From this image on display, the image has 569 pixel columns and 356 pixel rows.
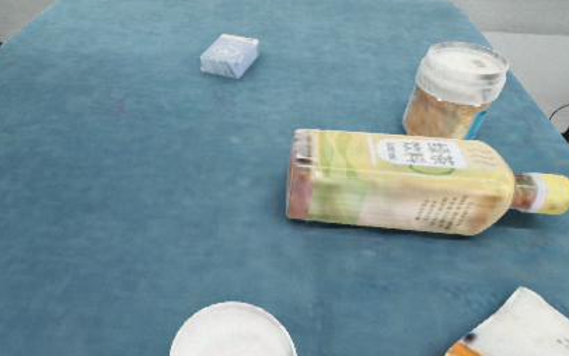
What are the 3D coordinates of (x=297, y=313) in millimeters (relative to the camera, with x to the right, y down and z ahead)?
(7, 91, 271)

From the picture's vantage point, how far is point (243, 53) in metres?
0.507

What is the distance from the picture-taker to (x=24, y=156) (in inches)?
14.11

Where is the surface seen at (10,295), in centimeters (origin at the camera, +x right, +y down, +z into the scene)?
(-19.0, 8.1, 25.1)

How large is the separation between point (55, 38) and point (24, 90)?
15.1 cm

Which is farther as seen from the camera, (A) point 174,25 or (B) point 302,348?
(A) point 174,25

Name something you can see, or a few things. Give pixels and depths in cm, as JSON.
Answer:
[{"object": "yellow tea bottle", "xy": [370, 189], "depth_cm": 30.2}]

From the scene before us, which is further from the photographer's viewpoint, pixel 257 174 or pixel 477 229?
pixel 257 174

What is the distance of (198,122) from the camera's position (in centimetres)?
42.6

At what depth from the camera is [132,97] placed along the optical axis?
453 mm

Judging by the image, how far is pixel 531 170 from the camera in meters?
0.415

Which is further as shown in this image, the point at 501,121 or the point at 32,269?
the point at 501,121

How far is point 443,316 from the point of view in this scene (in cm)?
28.4

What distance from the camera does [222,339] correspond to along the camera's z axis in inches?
6.70

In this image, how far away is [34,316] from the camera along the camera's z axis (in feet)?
0.797

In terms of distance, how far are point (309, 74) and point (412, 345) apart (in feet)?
1.163

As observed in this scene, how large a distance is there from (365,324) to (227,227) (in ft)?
0.402

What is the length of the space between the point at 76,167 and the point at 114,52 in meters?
0.248
